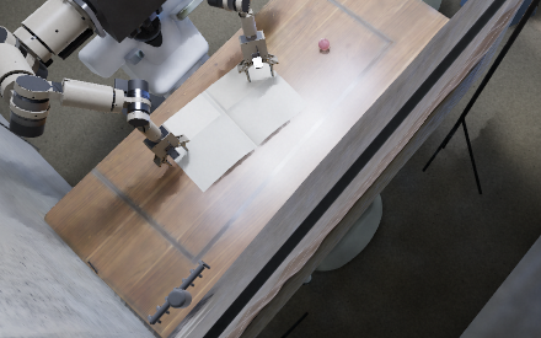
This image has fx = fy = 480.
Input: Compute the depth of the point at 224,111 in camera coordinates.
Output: 1.71 m
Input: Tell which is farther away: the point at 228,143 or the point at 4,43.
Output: the point at 228,143
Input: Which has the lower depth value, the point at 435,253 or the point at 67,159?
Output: the point at 435,253
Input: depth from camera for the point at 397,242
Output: 2.35 m
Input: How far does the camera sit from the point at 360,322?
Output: 2.24 m
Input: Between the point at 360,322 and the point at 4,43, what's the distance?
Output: 1.79 m
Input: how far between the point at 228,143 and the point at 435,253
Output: 1.28 m
